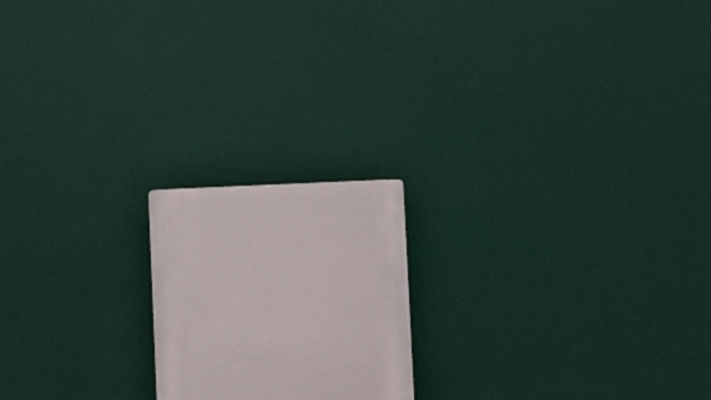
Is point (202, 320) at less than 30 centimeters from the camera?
Yes
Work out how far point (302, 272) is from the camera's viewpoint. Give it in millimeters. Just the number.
179
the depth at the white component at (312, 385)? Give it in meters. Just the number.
0.179
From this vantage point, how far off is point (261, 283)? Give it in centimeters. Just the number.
17.9
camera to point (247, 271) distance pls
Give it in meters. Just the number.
0.179
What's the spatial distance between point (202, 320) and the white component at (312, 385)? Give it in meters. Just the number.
0.019
